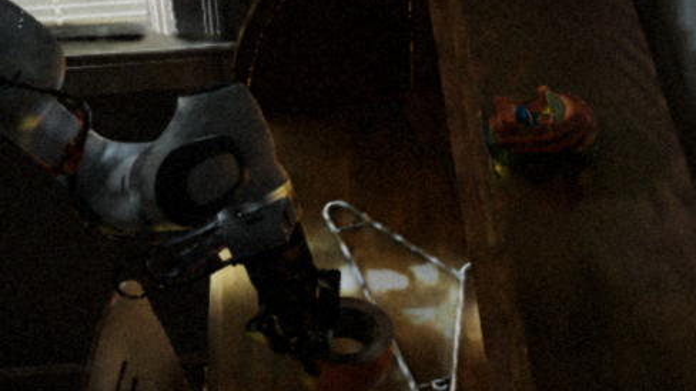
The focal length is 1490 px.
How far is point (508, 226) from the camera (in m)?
1.542
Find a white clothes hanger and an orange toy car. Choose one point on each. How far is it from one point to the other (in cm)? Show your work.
White clothes hanger: at (455, 343), depth ≈ 194.7 cm
Orange toy car: at (509, 123), depth ≈ 158.1 cm
Difference in the image plane ≈ 33.0 cm
Depth difference = 194.7 - 158.1 = 36.6 cm
Straight-line distance = √(difference in the image plane² + depth difference²) = √(33.0² + 36.6²) = 49.3 cm
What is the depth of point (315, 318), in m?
1.697
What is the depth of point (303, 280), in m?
1.691
